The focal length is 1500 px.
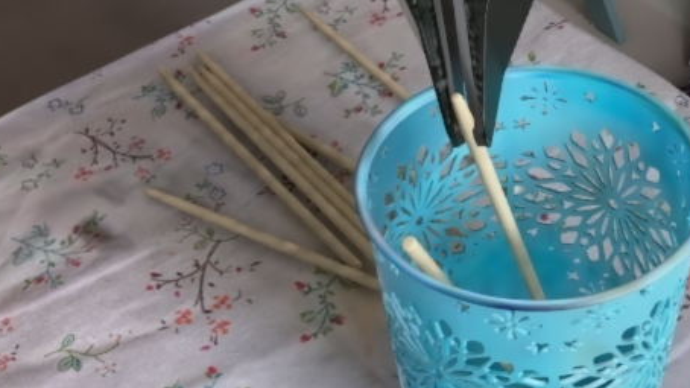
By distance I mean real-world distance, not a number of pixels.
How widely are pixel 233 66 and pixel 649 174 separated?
242 mm

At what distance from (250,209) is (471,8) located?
0.302 metres

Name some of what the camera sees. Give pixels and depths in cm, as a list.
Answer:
- teal perforated utensil cup (587, 355): 53.4 cm
- chopstick (485, 171): 53.0 cm

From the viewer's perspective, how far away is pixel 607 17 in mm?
1248

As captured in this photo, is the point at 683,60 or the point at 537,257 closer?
the point at 537,257

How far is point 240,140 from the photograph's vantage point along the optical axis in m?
0.809

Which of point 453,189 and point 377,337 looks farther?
point 377,337

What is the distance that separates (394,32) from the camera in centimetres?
86.4

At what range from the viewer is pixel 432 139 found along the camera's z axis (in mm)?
606

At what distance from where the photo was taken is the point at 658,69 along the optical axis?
1.225m

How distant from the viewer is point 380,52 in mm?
852

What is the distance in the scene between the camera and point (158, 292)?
735 millimetres

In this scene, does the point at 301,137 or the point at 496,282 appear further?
the point at 301,137

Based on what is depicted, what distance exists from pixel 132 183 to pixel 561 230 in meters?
0.251

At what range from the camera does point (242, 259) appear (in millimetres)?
748

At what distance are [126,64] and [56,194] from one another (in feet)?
0.349

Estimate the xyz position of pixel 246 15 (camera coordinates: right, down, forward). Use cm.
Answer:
(-5.8, -10.5, 88.1)

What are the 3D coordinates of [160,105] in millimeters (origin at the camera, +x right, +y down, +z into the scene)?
(-103, -49, 832)
